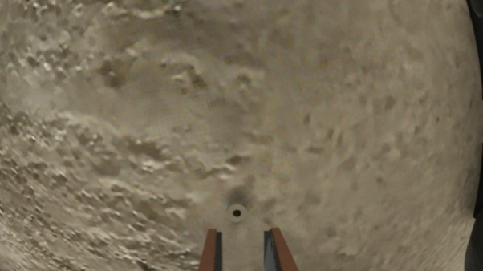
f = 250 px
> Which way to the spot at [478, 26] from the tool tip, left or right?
right
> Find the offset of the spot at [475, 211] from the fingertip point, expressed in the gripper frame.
right: 29.4 cm, down: 4.6 cm, forward: 4.4 cm
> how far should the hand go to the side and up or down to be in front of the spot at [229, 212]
left: 0.7 cm, up: 0.1 cm
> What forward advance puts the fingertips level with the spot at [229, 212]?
about 3.7 cm
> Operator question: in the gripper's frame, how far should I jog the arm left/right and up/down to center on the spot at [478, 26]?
right: 22.2 cm, up: 15.4 cm
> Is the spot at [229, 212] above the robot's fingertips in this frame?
yes
